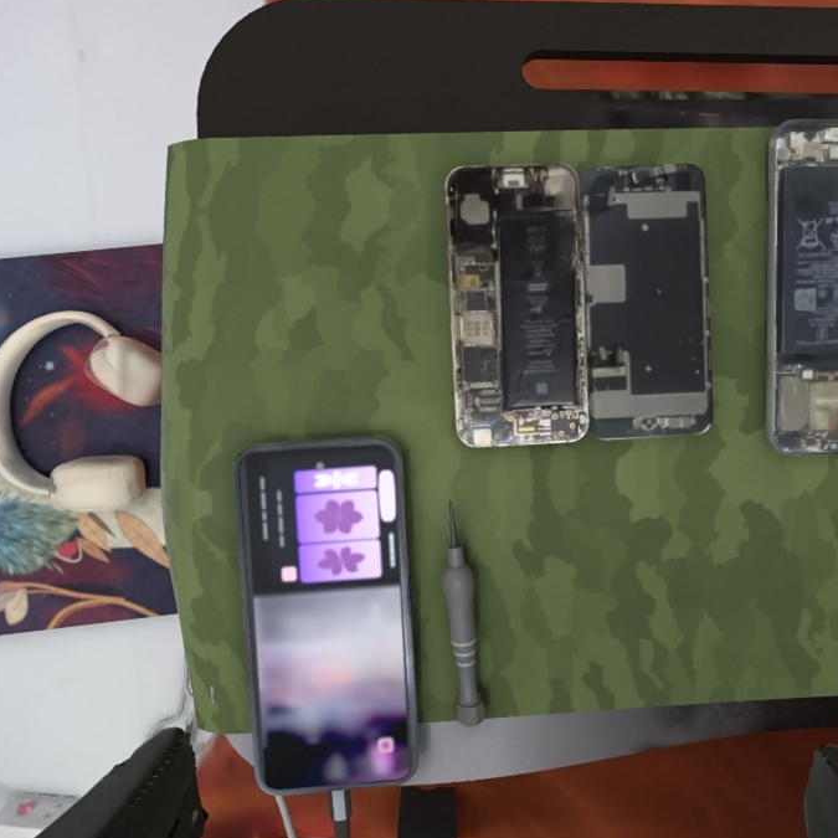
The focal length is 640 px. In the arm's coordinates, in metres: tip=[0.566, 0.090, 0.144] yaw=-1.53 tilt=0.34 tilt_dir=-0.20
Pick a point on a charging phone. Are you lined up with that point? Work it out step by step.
Charging phone: at (337, 713)
Where the gripper would land: (452, 458)
Offset right in the image ≈ -0.057 m
Offset up in the image ≈ -0.123 m
Image right, in the arm's axes = (cos(yaw), sin(yaw)) = (cos(-1.53), sin(-1.53)) = (0.041, -0.999)
Image up, in the arm's axes = (-sin(yaw), cos(yaw)) = (0.999, 0.041)
Move = offset right × image right + offset up × image up = -0.057 × (0.041, -0.999) + (-0.123) × (0.999, 0.041) = (-0.125, 0.052) m
Goal = tip + move = (0.566, 0.090) + (-0.125, 0.052) = (0.441, 0.142) m
Distance to move = √((-0.125)² + 0.052²) = 0.135 m
Lined up (within 0.02 m)? 0.135 ≥ 0.02, so no
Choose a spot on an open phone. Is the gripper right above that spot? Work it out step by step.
Open phone: at (538, 323)
Where the gripper would land: (452, 458)
Offset right in the image ≈ 0.042 m
Offset up in the image ≈ 0.068 m
Image right, in the arm's axes = (cos(yaw), sin(yaw)) = (cos(-1.53), sin(-1.53)) = (0.041, -0.999)
Image up, in the arm's axes = (-sin(yaw), cos(yaw)) = (0.999, 0.041)
Move = offset right × image right + offset up × image up = 0.042 × (0.041, -0.999) + 0.068 × (0.999, 0.041) = (0.070, -0.039) m
Goal = tip + move = (0.566, 0.090) + (0.070, -0.039) = (0.636, 0.051) m
Distance to move = √(0.070² + (-0.039)²) = 0.080 m
Lined up (within 0.02 m)? 0.080 ≥ 0.02, so no
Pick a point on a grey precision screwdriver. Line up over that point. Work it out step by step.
Grey precision screwdriver: at (464, 642)
Where the gripper would land: (452, 458)
Offset right in the image ≈ 0.005 m
Offset up in the image ≈ -0.087 m
Image right, in the arm's axes = (cos(yaw), sin(yaw)) = (cos(-1.53), sin(-1.53)) = (0.041, -0.999)
Image up, in the arm's axes = (-sin(yaw), cos(yaw)) = (0.999, 0.041)
Move = offset right × image right + offset up × image up = 0.005 × (0.041, -0.999) + (-0.087) × (0.999, 0.041) = (-0.087, -0.009) m
Goal = tip + move = (0.566, 0.090) + (-0.087, -0.009) = (0.479, 0.081) m
Distance to move = √((-0.087)² + (-0.009)²) = 0.087 m
Lined up before moving (within 0.02 m)? 0.087 ≥ 0.02, so no
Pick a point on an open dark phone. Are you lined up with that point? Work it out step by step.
Open dark phone: at (823, 227)
Where the gripper would land: (452, 458)
Offset right in the image ≈ 0.183 m
Offset up in the image ≈ 0.117 m
Image right, in the arm's axes = (cos(yaw), sin(yaw)) = (cos(-1.53), sin(-1.53)) = (0.041, -0.999)
Image up, in the arm's axes = (-sin(yaw), cos(yaw)) = (0.999, 0.041)
Move = offset right × image right + offset up × image up = 0.183 × (0.041, -0.999) + 0.117 × (0.999, 0.041) = (0.124, -0.178) m
Goal = tip + move = (0.566, 0.090) + (0.124, -0.178) = (0.690, -0.088) m
Distance to move = √(0.124² + (-0.178)²) = 0.217 m
Lined up (within 0.02 m)? 0.217 ≥ 0.02, so no
